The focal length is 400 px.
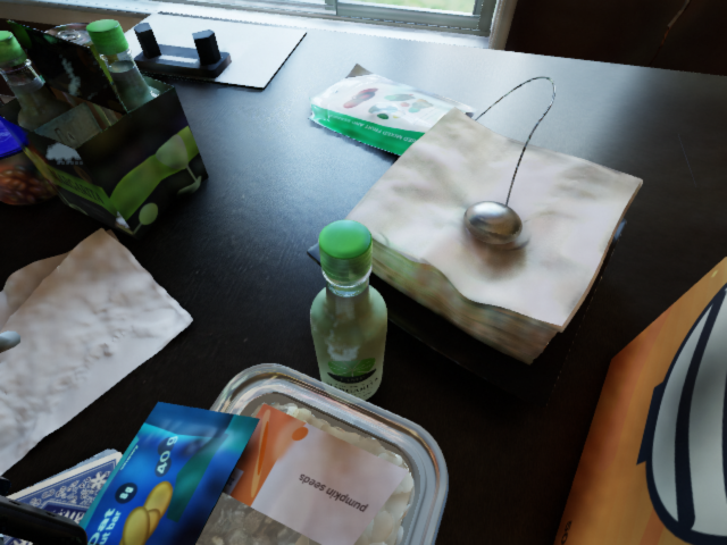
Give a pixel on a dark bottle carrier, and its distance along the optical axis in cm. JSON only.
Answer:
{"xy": [103, 179], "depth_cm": 34.2}

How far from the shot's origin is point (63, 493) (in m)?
0.252

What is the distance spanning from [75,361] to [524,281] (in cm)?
34.7

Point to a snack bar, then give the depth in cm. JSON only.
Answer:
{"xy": [151, 495], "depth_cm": 19.4}

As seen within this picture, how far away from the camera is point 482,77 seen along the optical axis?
0.605 meters

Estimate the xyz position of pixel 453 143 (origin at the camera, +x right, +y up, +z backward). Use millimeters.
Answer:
(79, 112, -345)

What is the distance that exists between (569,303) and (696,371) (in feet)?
0.245

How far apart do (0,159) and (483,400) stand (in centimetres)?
49.5

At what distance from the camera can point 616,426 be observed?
24.8cm

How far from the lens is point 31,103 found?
34.0 centimetres

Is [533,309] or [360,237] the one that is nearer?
[360,237]

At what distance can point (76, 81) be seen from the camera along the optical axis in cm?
34.3

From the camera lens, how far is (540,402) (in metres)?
0.262

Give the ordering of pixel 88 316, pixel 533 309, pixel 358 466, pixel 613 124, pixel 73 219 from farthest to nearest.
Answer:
pixel 613 124 > pixel 73 219 > pixel 88 316 > pixel 533 309 > pixel 358 466

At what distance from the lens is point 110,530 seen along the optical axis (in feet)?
0.609

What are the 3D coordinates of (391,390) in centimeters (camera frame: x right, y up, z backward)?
(2.2, -9.2, -30.8)

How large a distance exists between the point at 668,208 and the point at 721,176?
4.09 inches

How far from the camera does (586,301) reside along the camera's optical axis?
31.3 cm

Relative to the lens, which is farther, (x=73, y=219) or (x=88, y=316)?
(x=73, y=219)
